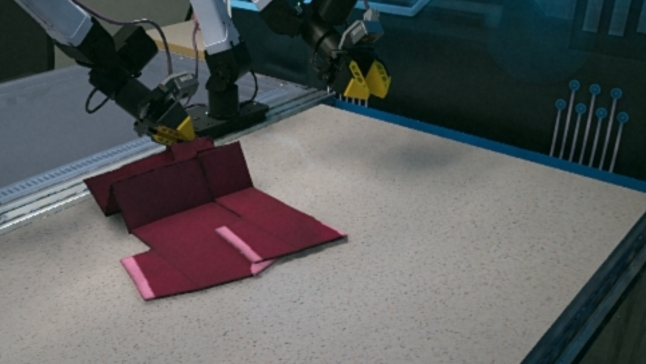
Of the shirt near (x=232, y=228) and the spot at pixel (x=578, y=47), the shallower in depth is the shirt near (x=232, y=228).
Between the spot at pixel (x=372, y=20) and the spot at pixel (x=454, y=361), the one more in the foreground is the spot at pixel (x=454, y=361).
Looking at the spot at pixel (x=435, y=261) and the spot at pixel (x=504, y=189), the camera sits closer to the spot at pixel (x=435, y=261).
The camera sees the spot at pixel (x=127, y=226) at a depth of 97 cm.
